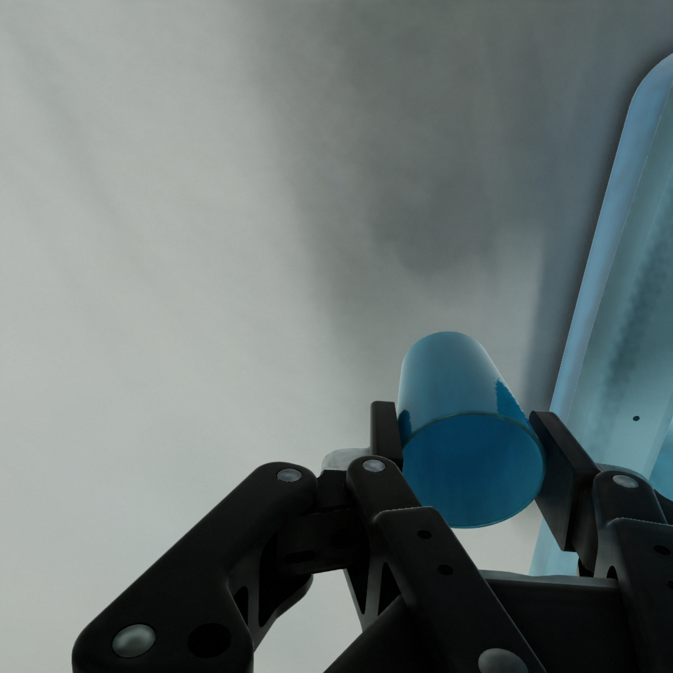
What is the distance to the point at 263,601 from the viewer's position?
0.379 ft

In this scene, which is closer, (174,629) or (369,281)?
(174,629)

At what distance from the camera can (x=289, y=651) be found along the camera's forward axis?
16.95 inches

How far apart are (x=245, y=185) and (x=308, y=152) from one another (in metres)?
0.03

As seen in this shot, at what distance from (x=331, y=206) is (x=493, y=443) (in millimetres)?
137

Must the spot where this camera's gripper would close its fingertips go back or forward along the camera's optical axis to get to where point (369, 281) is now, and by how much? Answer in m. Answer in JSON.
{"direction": "forward", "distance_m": 0.111}

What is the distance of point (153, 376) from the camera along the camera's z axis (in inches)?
12.47

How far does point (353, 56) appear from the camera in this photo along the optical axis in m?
0.23

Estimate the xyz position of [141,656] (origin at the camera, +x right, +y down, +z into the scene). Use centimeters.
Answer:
(-2.5, 4.1, 7.4)

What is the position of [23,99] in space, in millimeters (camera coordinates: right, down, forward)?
(-137, -103, 250)

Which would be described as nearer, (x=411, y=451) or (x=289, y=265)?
(x=411, y=451)

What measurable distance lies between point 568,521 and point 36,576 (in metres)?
0.40

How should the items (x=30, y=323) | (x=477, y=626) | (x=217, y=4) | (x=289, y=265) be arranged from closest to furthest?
(x=477, y=626), (x=217, y=4), (x=289, y=265), (x=30, y=323)

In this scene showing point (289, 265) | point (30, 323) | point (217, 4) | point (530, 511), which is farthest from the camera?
point (530, 511)

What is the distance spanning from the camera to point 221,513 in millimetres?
105

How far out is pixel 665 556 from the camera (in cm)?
9.2

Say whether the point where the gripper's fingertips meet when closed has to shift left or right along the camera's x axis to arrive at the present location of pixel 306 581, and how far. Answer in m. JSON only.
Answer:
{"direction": "left", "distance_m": 0.043}

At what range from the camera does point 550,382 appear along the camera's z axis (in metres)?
0.30

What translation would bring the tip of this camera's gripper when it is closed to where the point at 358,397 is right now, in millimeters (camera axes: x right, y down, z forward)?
(-24, 5, 145)

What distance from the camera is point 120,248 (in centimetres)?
28.1

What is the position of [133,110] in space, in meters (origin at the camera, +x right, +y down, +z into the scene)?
(-0.088, -0.098, 0.250)

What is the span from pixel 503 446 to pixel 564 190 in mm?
137

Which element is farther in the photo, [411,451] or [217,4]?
[217,4]

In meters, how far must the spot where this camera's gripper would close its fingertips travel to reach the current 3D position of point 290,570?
0.07

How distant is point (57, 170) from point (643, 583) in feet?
0.90

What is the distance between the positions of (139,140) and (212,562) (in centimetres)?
21.6

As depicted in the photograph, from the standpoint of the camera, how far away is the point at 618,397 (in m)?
0.19
